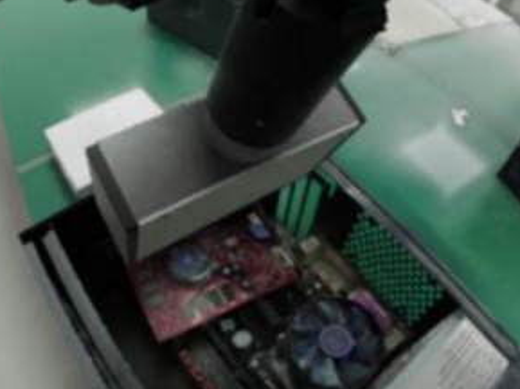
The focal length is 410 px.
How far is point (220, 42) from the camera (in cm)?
69.9
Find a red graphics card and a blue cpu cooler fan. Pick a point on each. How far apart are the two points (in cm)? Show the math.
Red graphics card: at (204, 290), depth ≈ 41.3 cm
Blue cpu cooler fan: at (339, 366), depth ≈ 36.1 cm
Difference across the image ≈ 14.7 cm
Depth difference = 41.3 − 36.1 = 5.2 cm
Straight-line distance = √(difference across the image² + depth difference²) = √(14.7² + 5.2²) = 15.6 cm
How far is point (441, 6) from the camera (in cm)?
109.4
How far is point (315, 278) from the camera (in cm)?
46.3
